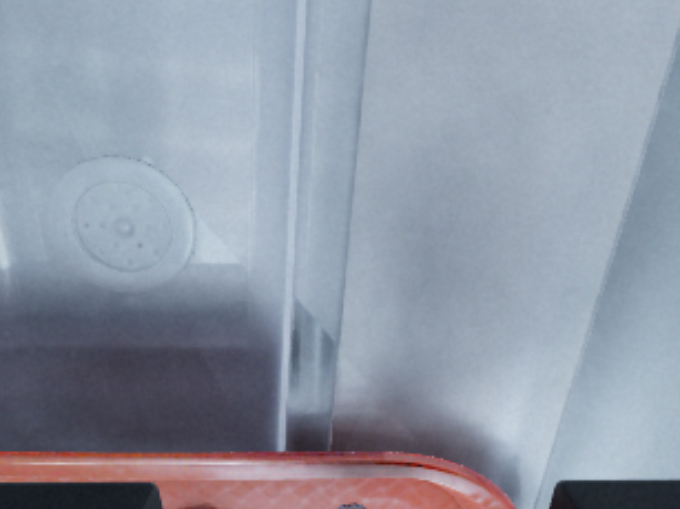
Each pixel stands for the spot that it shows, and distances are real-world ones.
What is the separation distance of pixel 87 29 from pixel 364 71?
11.7cm

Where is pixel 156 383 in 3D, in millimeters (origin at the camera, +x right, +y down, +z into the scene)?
(-91, 64, 252)

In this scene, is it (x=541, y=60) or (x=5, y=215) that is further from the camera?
(x=5, y=215)

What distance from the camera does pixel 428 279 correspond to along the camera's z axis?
0.166m

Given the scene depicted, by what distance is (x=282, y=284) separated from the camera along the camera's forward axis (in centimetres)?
22.0

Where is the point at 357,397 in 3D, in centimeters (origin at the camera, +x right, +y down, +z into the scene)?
(0.6, 5.2, 18.4)

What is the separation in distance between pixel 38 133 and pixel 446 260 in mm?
167

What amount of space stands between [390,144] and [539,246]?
0.060 meters

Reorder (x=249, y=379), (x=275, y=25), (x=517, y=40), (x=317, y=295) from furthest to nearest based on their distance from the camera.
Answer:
(x=249, y=379) → (x=275, y=25) → (x=317, y=295) → (x=517, y=40)

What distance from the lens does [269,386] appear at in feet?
0.818

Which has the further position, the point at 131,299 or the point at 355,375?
the point at 131,299

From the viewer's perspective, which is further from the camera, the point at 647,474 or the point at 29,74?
the point at 647,474

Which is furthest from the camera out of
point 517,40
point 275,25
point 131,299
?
point 131,299

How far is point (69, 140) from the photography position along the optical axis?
20.2cm

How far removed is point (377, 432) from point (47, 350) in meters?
0.162

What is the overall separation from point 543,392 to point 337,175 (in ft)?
0.372

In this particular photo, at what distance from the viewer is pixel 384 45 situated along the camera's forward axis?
0.136 meters

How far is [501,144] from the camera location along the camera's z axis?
0.487 ft

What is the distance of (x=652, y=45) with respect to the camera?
0.454 ft

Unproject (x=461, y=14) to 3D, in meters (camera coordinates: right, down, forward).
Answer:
(0.033, -0.065, 0.133)

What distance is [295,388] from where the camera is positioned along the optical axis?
17.8 centimetres

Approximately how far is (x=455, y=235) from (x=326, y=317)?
49 mm

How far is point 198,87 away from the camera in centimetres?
19.5
